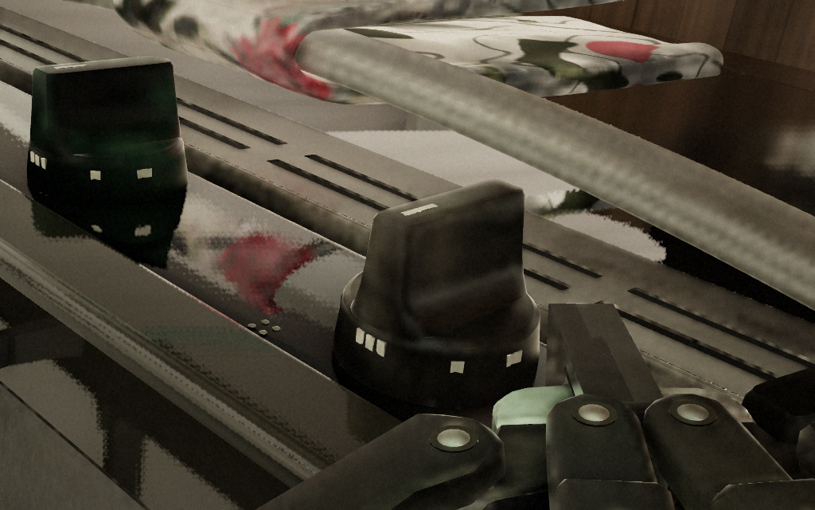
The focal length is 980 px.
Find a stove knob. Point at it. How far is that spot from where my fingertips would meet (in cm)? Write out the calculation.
Where the fingertips would meet: at (577, 358), depth ≈ 17.1 cm
Stove knob: at (118, 148), depth ≈ 32.3 cm
Ahead = object depth − fingertip depth = 32.3 − 17.1 = 15.2 cm
Right of the fingertips ≈ -12.5 cm
Down from the fingertips ≈ -5.3 cm
Total distance = √(ahead² + right² + down²) = √(15.2² + (-12.5)² + (-5.3)²) = 20.4 cm
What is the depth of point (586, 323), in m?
0.158
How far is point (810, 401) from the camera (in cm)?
16.4
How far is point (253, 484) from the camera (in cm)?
18.8
